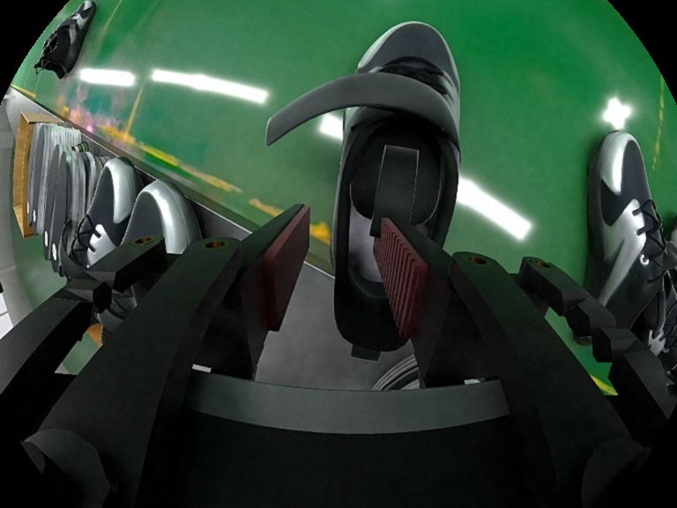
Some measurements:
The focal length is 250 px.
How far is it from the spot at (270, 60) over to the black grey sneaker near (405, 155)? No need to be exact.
about 0.21 m

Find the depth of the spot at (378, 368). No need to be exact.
about 0.23 m

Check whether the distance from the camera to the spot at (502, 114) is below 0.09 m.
no

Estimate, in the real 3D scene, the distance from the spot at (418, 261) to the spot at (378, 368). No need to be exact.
about 0.20 m

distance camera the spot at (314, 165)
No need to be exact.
about 0.22 m

